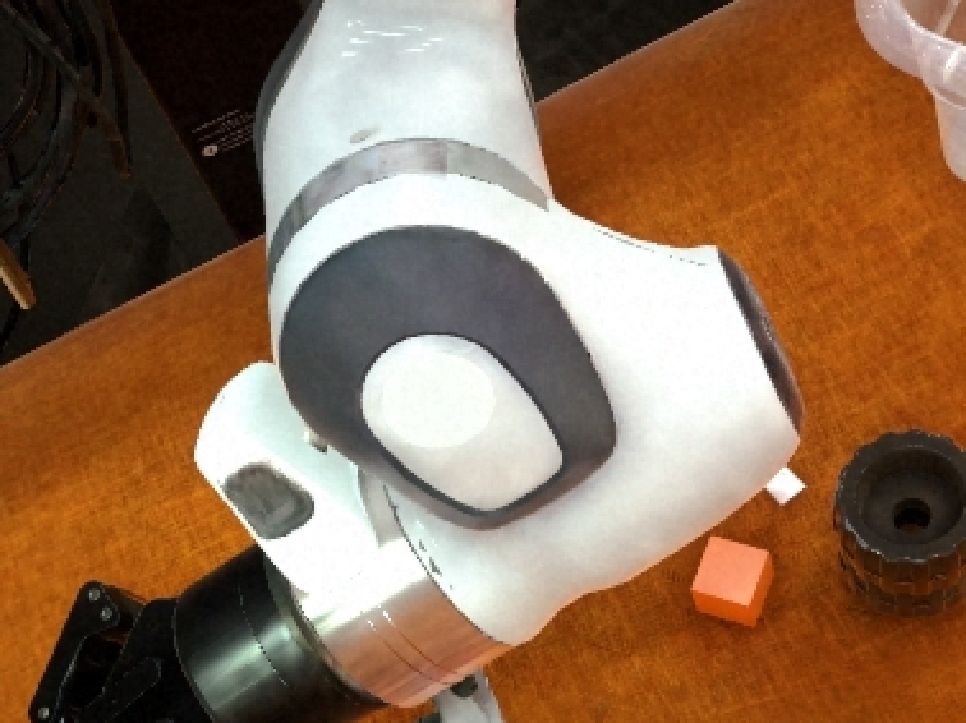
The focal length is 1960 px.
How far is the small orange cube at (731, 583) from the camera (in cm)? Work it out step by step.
Actual size ≈ 3.3 cm
Opposite edges: (721, 617), (743, 544)
Apparent size = √((743 − 721)² + (617 − 544)²) = 76 px
Depth = focal length × actual size ÷ apparent size = 1960 × 3.3 ÷ 76 = 85.1 cm
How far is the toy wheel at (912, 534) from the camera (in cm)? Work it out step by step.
Actual size ≈ 6.5 cm
Opposite edges: (912, 429), (912, 595)
Apparent size = 595 − 429 = 166 px
Depth = focal length × actual size ÷ apparent size = 1960 × 6.5 ÷ 166 = 76.7 cm
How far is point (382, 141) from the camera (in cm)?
59.9
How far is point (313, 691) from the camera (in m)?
0.676
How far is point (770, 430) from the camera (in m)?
0.623
